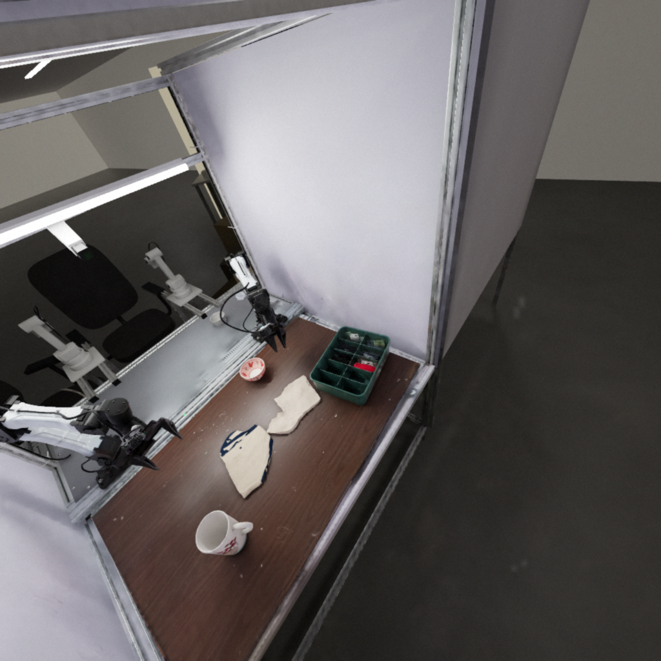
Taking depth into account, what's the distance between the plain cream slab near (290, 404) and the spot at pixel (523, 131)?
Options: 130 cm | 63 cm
130 cm
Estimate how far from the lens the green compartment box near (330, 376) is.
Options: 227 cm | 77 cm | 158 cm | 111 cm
111 cm
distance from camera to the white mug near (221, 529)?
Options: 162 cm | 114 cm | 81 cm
81 cm
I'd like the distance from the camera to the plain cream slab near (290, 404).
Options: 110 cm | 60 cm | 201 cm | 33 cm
110 cm
